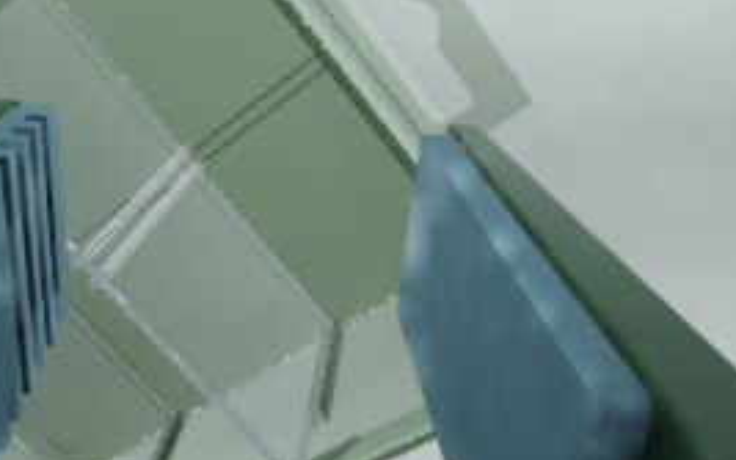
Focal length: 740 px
the depth at the surface at (654, 108)?
A) 27 cm
B) 15 cm
B)
the depth at the surface at (489, 183)?
A) 13 cm
B) 3 cm
C) 7 cm
C)
the depth at the surface at (709, 122)?
A) 15 cm
B) 22 cm
C) 10 cm
A)
the depth at the surface at (646, 130)?
A) 15 cm
B) 8 cm
A)
